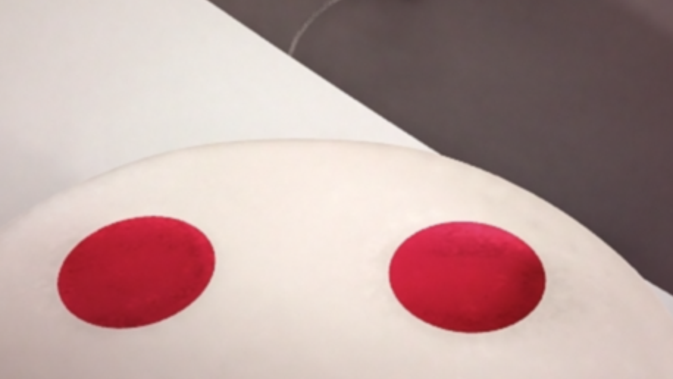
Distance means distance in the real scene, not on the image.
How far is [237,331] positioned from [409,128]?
0.815 meters

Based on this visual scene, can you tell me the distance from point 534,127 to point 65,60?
63.5cm

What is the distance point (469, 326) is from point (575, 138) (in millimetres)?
737

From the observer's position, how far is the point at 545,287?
0.088m

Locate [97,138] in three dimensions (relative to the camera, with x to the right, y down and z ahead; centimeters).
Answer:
(-5.8, -1.2, 21.3)

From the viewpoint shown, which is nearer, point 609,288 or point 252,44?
point 609,288

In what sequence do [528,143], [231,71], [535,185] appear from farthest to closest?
[535,185]
[528,143]
[231,71]

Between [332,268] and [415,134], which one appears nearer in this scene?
[332,268]

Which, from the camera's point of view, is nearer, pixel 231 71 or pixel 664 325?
pixel 664 325

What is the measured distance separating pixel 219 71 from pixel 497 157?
2.193 ft

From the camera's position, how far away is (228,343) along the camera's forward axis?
8.3 cm

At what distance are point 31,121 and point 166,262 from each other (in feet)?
0.433

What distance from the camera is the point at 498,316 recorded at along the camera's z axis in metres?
0.085

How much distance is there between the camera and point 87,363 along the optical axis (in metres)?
0.081

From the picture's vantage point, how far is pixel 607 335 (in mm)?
83

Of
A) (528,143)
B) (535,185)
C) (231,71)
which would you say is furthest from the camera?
(535,185)

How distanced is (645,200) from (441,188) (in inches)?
30.72

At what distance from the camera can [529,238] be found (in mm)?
93

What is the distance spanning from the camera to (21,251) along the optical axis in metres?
0.093

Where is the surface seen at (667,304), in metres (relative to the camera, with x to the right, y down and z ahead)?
(0.097, 0.034, 0.252)

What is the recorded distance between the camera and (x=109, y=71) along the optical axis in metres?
0.220

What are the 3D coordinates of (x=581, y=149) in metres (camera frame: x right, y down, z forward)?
(0.226, -0.037, 0.799)

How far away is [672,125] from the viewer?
720 mm
